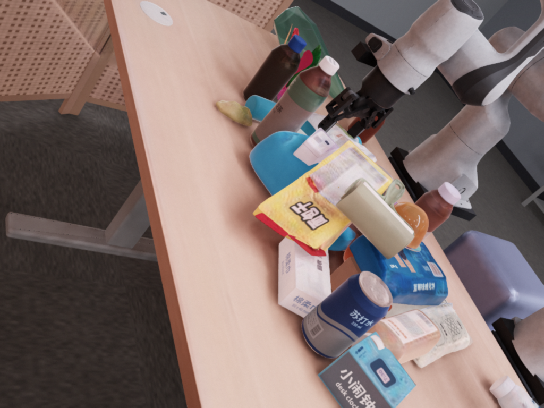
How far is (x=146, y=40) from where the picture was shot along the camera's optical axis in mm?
1094

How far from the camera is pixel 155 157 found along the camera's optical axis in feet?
2.82

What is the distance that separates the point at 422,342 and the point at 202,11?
2.989 feet

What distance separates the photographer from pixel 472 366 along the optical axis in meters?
1.00

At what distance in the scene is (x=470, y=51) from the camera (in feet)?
3.41

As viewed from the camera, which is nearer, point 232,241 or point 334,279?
point 232,241

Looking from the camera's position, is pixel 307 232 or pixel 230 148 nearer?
pixel 307 232

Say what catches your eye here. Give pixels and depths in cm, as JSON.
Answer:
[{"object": "blue box", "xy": [373, 367], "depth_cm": 72.3}, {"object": "yellow snack bag", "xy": [306, 215], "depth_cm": 84.6}, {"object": "blue drink can", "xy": [353, 314], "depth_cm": 72.8}]

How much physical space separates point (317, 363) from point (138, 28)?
705 mm

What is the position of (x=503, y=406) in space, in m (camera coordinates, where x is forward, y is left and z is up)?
(0.957, -0.374, -0.327)

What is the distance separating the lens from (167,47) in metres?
1.13

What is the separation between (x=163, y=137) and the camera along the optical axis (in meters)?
0.91

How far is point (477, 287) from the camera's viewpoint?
132.6cm

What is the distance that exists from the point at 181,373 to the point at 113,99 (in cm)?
153.3

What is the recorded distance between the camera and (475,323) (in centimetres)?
111.8

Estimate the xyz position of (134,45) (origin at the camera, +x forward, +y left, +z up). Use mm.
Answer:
(1051, 245, 282)

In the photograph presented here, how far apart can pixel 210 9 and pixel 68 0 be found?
1.442ft
